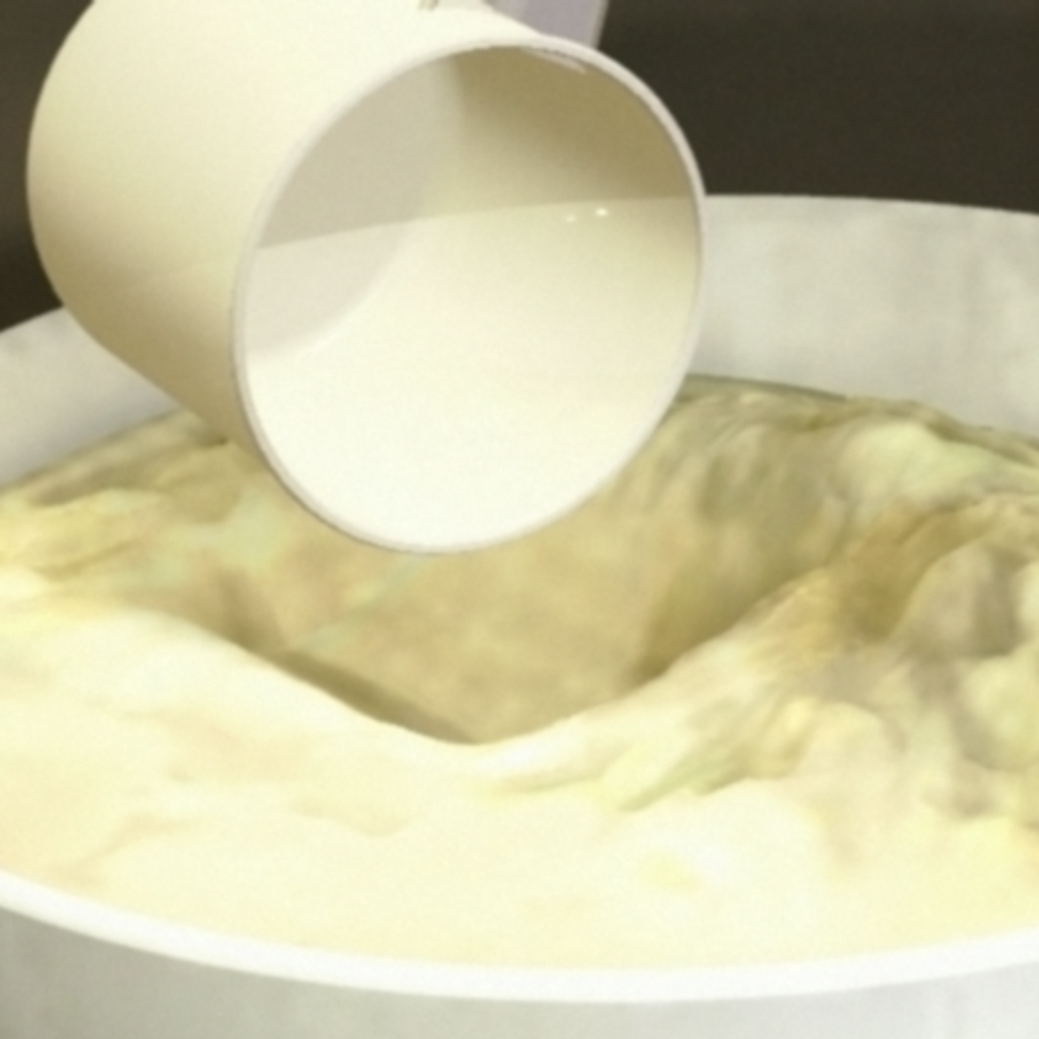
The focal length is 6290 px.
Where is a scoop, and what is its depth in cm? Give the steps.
Location: (455, 361)
Edge pixels: (48, 277), (710, 277)
Size in pixels = 710 - 48 = 662 px
Actual size ≈ 6.1 cm
Depth = focal length × actual size / size in pixels = 6290 × 6.1 / 662 = 58.0 cm
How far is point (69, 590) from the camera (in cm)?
56.5
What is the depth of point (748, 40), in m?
0.859
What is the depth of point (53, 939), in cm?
48.0
